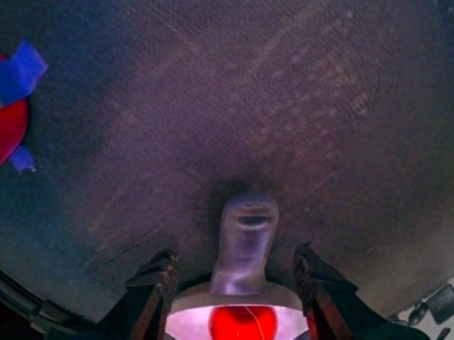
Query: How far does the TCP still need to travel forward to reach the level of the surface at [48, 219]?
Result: About 24 mm.
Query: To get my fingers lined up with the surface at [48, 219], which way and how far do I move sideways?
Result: Left by 137 mm.
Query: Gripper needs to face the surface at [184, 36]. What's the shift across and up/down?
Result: Left by 21 mm and up by 98 mm.
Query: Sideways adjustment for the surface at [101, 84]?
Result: Left by 60 mm.
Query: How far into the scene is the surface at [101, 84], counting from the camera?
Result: About 89 mm.
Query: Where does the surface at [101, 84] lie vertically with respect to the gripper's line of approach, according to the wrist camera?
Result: Up by 82 mm.
